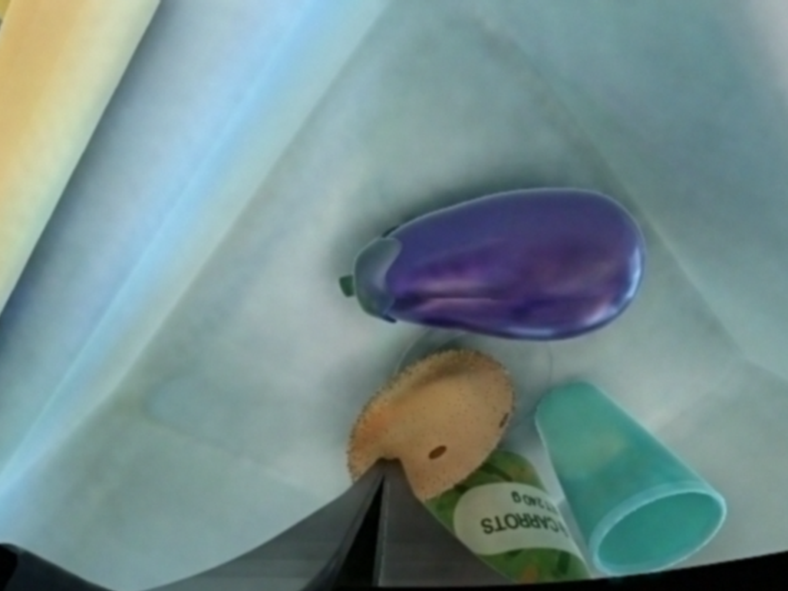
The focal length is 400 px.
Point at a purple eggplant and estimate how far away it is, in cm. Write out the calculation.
Pixel: (551, 274)
Edge pixels: (353, 264), (645, 264)
Span in the image = 645 - 353 = 292 px
True span ~ 6.8 cm
Distance = focal length * true span / span in the image = 400 * 6.8 / 292 = 9.3 cm
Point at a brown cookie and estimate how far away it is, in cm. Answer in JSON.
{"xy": [447, 415], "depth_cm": 11.2}
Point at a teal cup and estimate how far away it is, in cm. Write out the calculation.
Pixel: (660, 527)
Edge pixels: (577, 523), (655, 437)
Span in the image = sqrt((655 - 577)**2 + (523 - 437)**2) = 116 px
True span ~ 3.7 cm
Distance = focal length * true span / span in the image = 400 * 3.7 / 116 = 12.8 cm
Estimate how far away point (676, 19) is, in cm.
5.8
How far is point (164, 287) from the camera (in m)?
0.079
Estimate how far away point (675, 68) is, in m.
0.065
